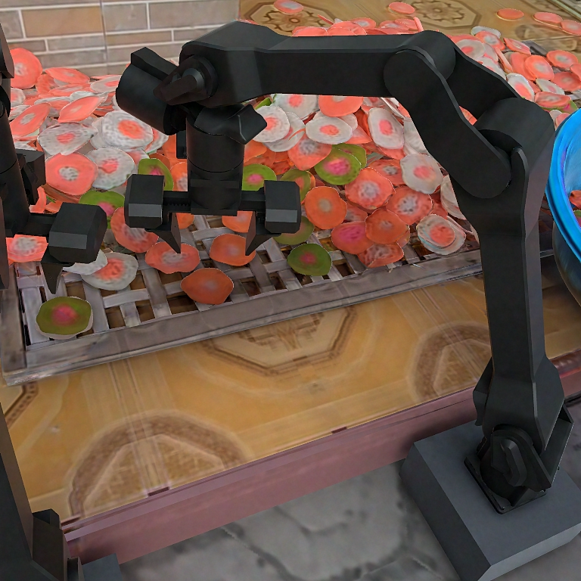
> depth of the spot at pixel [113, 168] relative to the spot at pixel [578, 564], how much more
5.9 inches.
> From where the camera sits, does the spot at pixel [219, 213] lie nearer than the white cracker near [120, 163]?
Yes.
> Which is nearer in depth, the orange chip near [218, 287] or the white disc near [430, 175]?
The orange chip.
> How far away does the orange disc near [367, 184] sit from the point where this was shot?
35.0 inches.
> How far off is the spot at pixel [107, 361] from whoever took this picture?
27.3 inches.
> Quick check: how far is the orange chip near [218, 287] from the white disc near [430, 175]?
14.2 inches.
